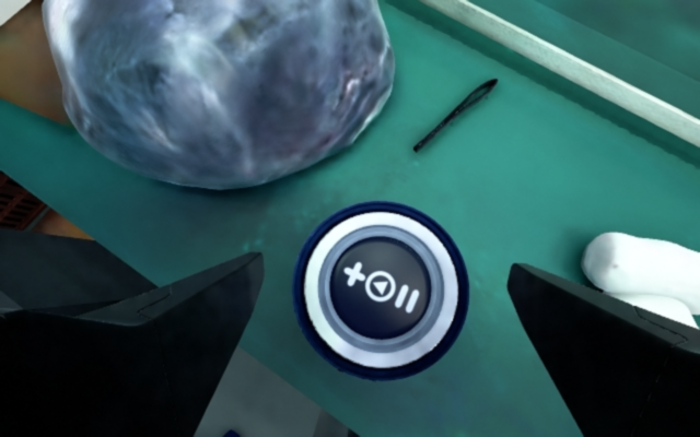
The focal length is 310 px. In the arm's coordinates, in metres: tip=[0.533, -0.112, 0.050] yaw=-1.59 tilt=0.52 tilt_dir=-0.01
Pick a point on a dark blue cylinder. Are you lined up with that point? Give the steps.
Dark blue cylinder: pixel (383, 255)
Spot straight below the gripper: (378, 272)
Gap right in the image ≈ 0.003 m
Gap up in the image ≈ 0.008 m
Image right, in the arm's axes = (cos(yaw), sin(yaw)) = (cos(-1.59), sin(-1.59)) = (-0.019, -1.000)
Image up, in the arm's axes = (-sin(yaw), cos(yaw)) = (1.000, -0.019)
Move = gap right * image right + gap up * image up = 0.003 * (-0.019, -1.000) + 0.008 * (1.000, -0.019) = (0.008, -0.003) m
New position = tip + move = (0.533, -0.112) + (0.008, -0.003) = (0.541, -0.115) m
Length of the move = sqrt(0.008^2 + (-0.003)^2) = 0.009 m
Lined up (within 0.02 m)? 0.009 < 0.02, so yes
